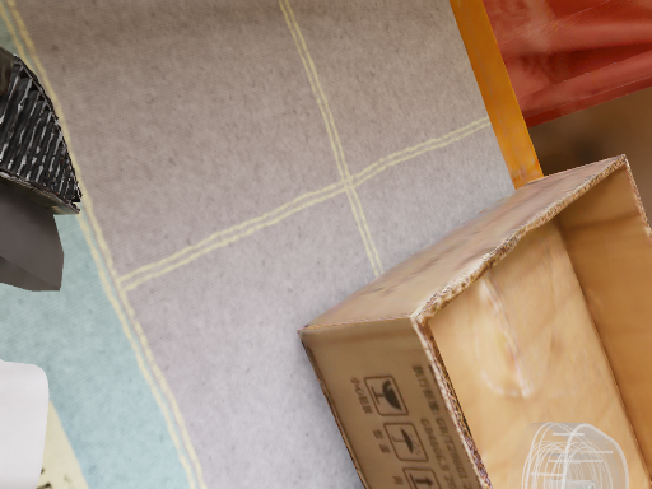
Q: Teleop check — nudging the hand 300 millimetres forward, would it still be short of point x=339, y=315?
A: no
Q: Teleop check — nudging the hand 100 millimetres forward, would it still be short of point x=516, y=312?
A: yes
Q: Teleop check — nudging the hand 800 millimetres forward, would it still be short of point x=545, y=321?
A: no
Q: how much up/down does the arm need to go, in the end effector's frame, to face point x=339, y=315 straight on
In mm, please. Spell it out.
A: fifty-three millimetres up
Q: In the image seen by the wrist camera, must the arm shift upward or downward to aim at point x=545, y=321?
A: up
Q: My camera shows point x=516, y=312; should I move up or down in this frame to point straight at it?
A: up
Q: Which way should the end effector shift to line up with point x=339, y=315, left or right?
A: right
